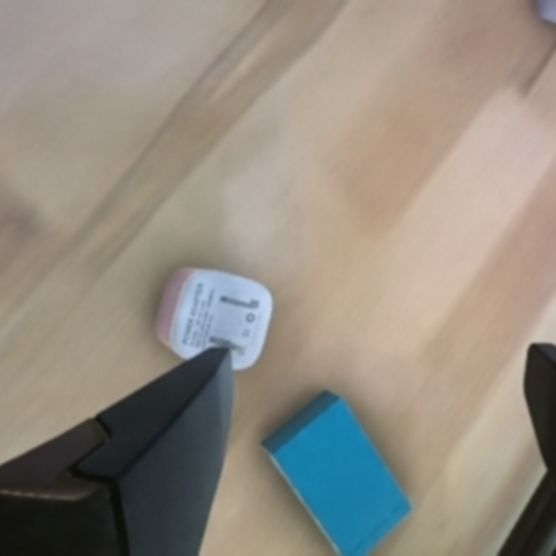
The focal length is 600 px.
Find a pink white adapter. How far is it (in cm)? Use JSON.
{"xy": [213, 301], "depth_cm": 18.2}
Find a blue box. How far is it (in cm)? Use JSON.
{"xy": [340, 451], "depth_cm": 22.4}
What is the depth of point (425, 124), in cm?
25.3
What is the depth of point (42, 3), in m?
0.191
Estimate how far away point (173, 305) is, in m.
0.187
